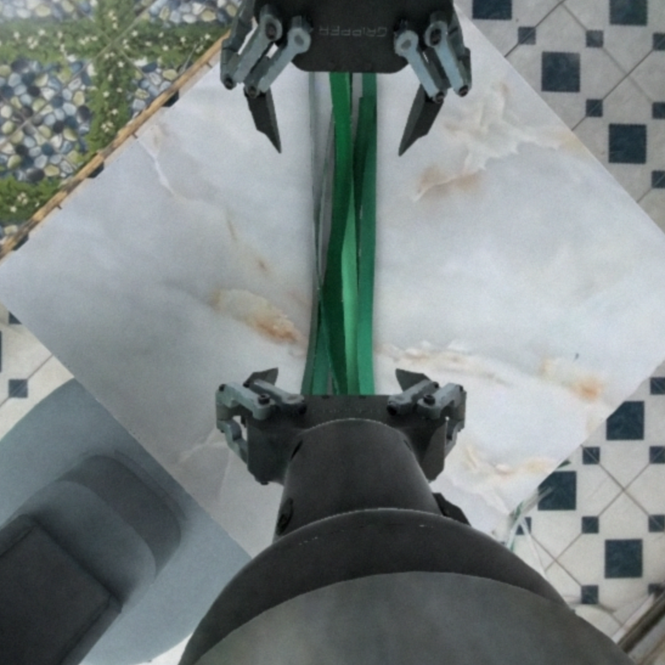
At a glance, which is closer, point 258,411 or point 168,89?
point 258,411

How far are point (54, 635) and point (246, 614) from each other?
0.613m

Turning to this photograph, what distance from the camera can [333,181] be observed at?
26.6 cm

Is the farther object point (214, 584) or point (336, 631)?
point (214, 584)

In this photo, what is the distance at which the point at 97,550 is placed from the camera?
420mm

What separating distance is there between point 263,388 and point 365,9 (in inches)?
7.36

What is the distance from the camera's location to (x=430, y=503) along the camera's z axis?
0.065 m

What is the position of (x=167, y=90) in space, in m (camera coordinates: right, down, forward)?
(-0.483, -0.712, 0.679)

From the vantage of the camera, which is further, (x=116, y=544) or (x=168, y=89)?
(x=168, y=89)

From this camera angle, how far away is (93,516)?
41.5 centimetres

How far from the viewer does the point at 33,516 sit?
41.3 cm

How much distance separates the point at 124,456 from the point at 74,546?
0.124 metres

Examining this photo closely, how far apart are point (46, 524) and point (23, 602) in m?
0.085

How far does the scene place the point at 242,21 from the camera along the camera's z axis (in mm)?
124

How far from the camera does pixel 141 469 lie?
19.05 inches

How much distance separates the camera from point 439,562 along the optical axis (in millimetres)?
36

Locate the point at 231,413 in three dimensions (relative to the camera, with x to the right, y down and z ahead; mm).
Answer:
(-60, 47, 153)
